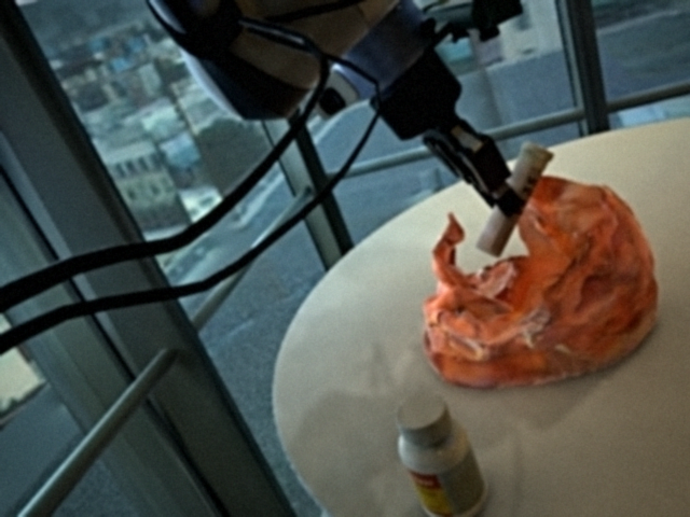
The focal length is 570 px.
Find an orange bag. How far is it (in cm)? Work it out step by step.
Position in the image: (478, 335)
Opposite edges: (424, 312), (651, 250)
Span in the image = √((651 - 424)² + (312 - 250)²) = 235 px
Real span ≈ 22.1 cm
Depth = focal length × real span / span in the image = 570 × 22.1 / 235 = 53.6 cm
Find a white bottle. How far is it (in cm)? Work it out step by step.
Position in the image: (456, 473)
Opposite edges: (414, 485), (476, 459)
Span in the image = √((476 - 414)² + (485 - 459)²) = 67 px
Real span ≈ 5.2 cm
Depth = focal length × real span / span in the image = 570 × 5.2 / 67 = 44.2 cm
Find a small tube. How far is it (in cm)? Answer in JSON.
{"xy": [504, 228], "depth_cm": 57.0}
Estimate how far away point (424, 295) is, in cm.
77.3
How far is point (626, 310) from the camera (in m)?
0.528
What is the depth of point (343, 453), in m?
0.560
